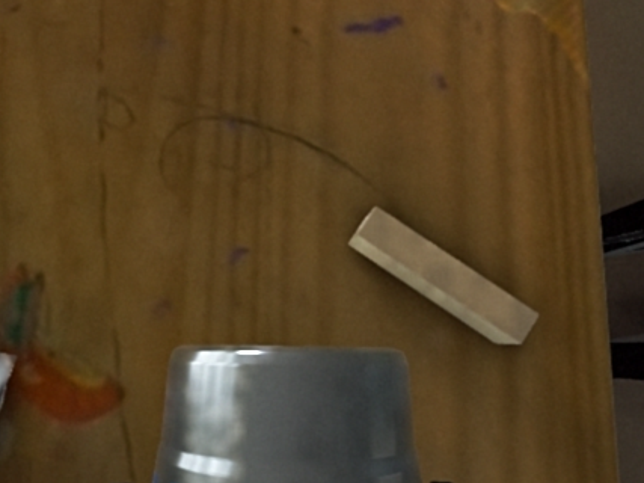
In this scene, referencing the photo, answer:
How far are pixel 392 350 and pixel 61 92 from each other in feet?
0.644

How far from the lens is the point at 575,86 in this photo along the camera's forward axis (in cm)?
27.6

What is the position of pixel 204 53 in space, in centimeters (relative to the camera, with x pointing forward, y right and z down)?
(26.3, -5.3, -8.5)

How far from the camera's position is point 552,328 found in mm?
257

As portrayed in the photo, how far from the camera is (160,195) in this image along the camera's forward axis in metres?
0.250

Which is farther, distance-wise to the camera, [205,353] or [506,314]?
[506,314]

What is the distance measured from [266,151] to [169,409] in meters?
0.145

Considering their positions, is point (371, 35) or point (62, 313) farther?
point (371, 35)

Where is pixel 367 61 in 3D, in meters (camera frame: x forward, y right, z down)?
(0.269, 0.020, -0.082)

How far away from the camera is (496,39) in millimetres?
277

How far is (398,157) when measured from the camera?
0.263 metres

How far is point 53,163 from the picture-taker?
0.248 metres

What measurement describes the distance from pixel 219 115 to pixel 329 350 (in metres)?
0.159

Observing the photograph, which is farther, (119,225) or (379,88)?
(379,88)

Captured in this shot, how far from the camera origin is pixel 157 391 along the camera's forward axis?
0.237m

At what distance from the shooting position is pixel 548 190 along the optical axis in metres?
0.267

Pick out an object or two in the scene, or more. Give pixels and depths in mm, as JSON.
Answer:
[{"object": "small wooden block", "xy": [426, 264], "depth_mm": 231}]

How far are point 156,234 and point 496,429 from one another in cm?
16.5
